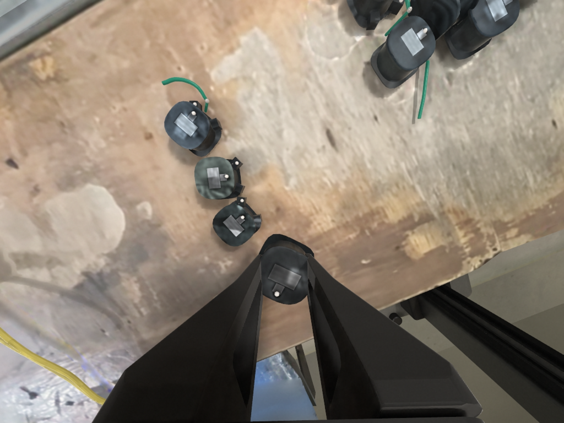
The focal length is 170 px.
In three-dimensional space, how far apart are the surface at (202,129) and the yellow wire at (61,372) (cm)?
24.9 centimeters

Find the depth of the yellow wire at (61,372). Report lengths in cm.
15.6 centimeters

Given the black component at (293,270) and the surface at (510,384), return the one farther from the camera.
The surface at (510,384)

